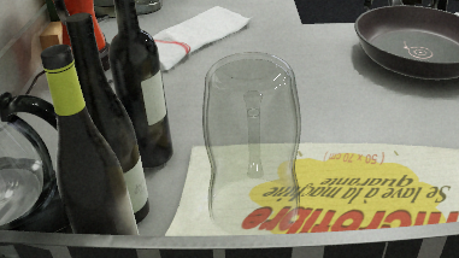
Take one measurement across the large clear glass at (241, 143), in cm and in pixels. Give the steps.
True size ≈ 11.0 cm
Opposite edges: (204, 143), (298, 143)
Apparent size = 298 - 204 = 94 px
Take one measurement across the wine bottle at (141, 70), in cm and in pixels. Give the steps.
True size ≈ 7.1 cm
Opposite edges: (112, 75), (161, 67)
Apparent size = √((161 - 112)² + (75 - 67)²) = 50 px
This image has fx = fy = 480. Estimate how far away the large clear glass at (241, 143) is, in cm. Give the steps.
Depth = focal length × true size / apparent size = 480 × 11.0 / 94 = 56.2 cm
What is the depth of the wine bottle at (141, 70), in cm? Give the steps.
Depth = focal length × true size / apparent size = 480 × 7.1 / 50 = 68.2 cm
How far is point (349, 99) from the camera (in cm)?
86.3
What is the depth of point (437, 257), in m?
0.489
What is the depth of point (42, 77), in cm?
107.2
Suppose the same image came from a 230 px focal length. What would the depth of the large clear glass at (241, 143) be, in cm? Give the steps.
Depth = focal length × true size / apparent size = 230 × 11.0 / 94 = 26.9 cm
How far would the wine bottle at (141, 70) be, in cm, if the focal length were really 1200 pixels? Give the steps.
Depth = focal length × true size / apparent size = 1200 × 7.1 / 50 = 170.4 cm
